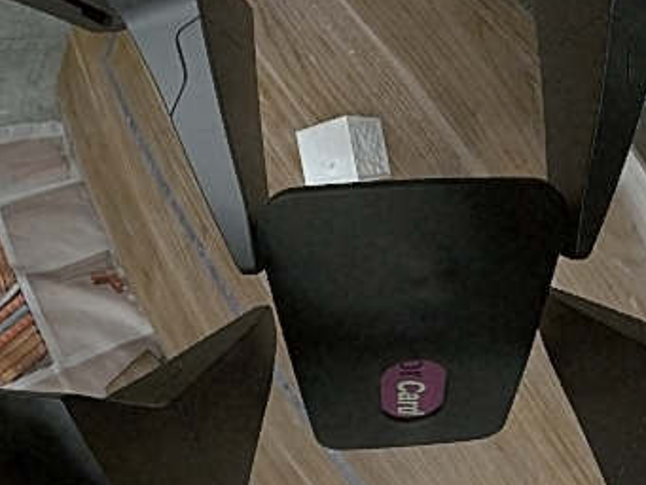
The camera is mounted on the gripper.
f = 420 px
the surface at <296, 160> offset left or right of the gripper:
Left by 79 millimeters
end effector line-up move for the surface at <527, 381>:
Right by 131 millimeters and down by 170 millimeters
the surface at <245, 46> side-to-side offset from the fingertips:
Left by 39 millimeters
the surface at <245, 46> offset above or below gripper aim (wrist camera):
Up by 70 millimeters
the surface at <296, 160> forward distance from tips along the approach axis:
330 millimeters
